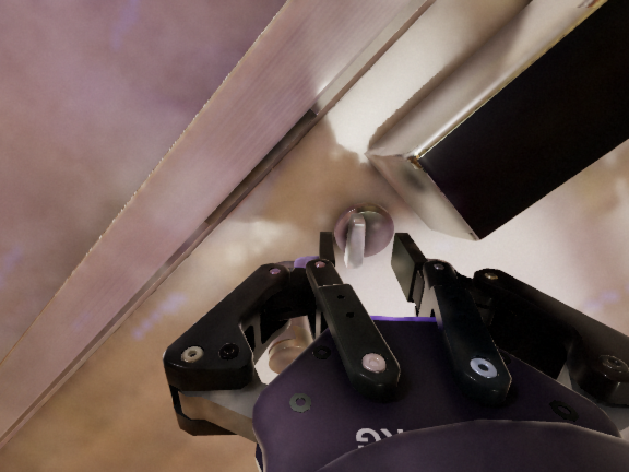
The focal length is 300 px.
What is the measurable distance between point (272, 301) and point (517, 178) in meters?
0.131

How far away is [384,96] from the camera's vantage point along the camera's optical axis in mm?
158

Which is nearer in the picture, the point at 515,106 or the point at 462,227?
the point at 515,106

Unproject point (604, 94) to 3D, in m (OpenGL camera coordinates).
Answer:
(0.124, 0.061, -0.133)

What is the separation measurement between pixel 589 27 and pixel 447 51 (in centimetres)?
5.2

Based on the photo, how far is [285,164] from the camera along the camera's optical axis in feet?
0.561

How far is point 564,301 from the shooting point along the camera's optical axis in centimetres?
24.8

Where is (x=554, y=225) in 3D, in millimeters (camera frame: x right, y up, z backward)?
(163, 7, -209)

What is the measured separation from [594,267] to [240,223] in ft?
0.863

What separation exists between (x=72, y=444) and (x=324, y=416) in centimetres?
38.7

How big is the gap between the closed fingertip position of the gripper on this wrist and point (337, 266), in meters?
0.044

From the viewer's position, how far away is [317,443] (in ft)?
0.199

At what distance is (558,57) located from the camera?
0.405ft

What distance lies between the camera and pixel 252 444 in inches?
12.72

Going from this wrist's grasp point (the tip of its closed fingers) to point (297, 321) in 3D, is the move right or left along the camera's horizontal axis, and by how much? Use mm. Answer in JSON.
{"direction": "left", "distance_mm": 37}

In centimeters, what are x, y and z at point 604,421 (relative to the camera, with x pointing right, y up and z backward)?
(6.4, -4.1, -6.9)

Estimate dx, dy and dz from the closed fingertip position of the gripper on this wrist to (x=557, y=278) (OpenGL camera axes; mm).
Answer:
(159, -26, -63)

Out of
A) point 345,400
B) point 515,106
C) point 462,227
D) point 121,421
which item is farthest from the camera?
point 121,421

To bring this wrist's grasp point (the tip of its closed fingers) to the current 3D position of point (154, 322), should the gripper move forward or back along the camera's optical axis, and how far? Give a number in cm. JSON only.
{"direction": "forward", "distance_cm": 5.2}

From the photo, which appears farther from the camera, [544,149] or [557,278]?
[557,278]

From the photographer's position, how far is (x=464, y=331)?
0.273 feet

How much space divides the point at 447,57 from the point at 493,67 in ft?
0.084

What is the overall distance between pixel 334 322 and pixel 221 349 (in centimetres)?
3.2

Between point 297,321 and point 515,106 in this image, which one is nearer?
point 515,106

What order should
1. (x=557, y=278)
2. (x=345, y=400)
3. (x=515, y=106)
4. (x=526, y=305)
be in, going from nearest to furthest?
1. (x=345, y=400)
2. (x=526, y=305)
3. (x=515, y=106)
4. (x=557, y=278)

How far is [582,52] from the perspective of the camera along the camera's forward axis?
0.123 metres

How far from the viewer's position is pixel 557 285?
0.238 meters
